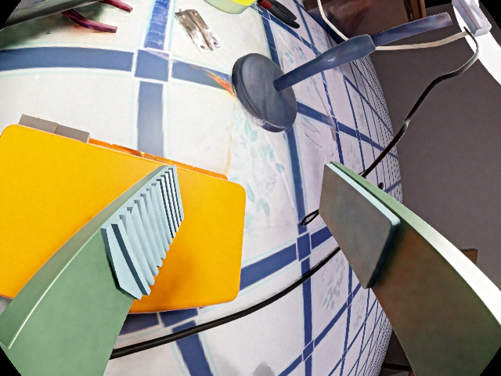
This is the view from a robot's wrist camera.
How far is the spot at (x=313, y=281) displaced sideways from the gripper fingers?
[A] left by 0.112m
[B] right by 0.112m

[B]

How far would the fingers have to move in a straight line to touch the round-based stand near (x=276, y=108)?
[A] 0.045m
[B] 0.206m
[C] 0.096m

[B]

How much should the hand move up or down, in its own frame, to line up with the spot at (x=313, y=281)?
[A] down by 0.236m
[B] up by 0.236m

[A]

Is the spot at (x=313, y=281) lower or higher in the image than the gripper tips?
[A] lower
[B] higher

[A]

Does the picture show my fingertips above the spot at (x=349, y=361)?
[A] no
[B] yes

[B]

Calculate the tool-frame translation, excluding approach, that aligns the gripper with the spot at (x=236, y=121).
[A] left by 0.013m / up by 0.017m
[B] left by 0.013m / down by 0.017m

[A]

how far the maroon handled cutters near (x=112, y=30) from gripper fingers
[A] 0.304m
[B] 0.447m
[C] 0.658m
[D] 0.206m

[D]

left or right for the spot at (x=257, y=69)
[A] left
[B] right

[B]

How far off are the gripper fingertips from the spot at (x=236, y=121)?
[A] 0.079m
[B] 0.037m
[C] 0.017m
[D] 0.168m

[D]

